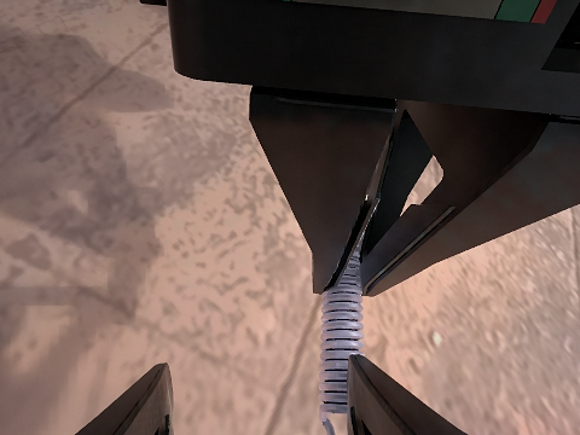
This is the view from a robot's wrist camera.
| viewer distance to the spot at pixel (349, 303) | 4.1 in. |
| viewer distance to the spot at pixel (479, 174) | 2.3 in. |
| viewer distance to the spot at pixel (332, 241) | 3.0 in. |
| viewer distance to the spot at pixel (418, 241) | 3.0 in. |
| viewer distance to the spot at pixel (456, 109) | 2.7 in. |
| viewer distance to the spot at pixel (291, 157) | 2.1 in. |
